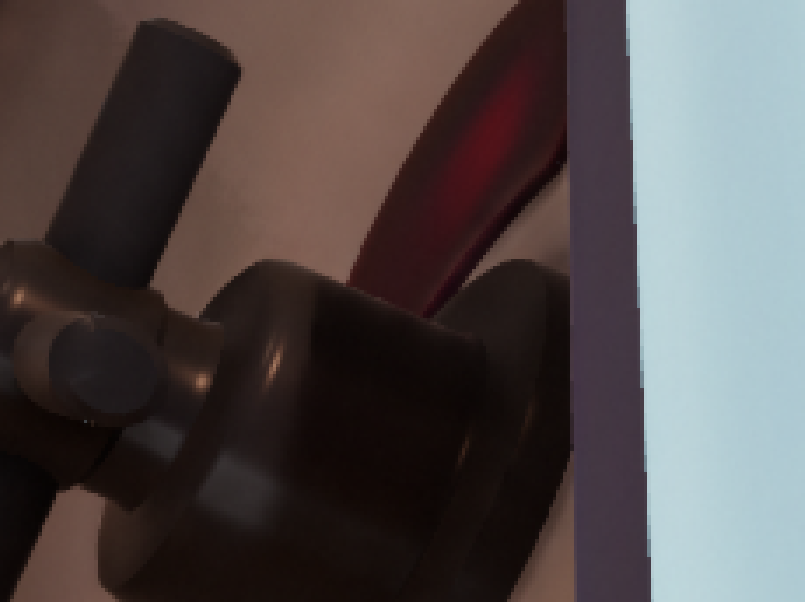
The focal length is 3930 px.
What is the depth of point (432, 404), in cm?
36.8
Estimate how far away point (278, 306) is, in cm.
36.8
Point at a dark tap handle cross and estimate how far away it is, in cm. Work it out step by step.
Location: (166, 61)
Endpoints: (91, 273), (197, 32)
Apparent size = √((197 − 91)² + (273 − 32)²) = 263 px
True size ≈ 2.5 cm
Distance from the camera = focal length × true size / apparent size = 3930 × 2.5 / 263 = 37.4 cm
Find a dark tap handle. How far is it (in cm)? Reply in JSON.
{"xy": [239, 498], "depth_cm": 36.3}
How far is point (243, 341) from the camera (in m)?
0.368
